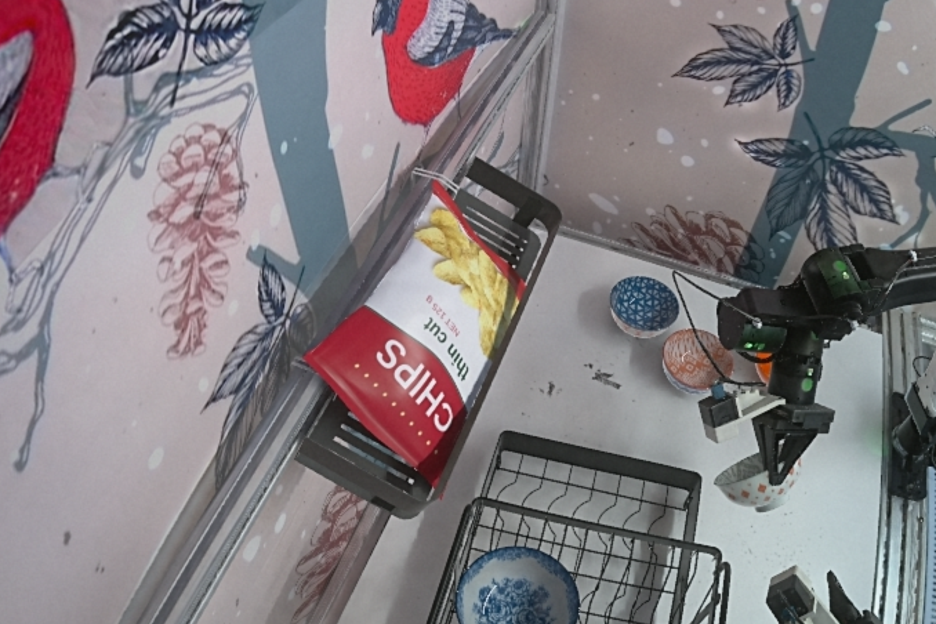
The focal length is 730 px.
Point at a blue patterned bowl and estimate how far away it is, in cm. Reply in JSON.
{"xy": [635, 296], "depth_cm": 120.2}
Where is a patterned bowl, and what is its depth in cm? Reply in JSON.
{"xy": [762, 497], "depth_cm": 77.5}
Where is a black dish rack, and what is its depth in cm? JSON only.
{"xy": [678, 478], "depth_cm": 93.9}
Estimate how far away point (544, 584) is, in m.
0.673
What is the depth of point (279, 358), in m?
0.636
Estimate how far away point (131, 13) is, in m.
0.342
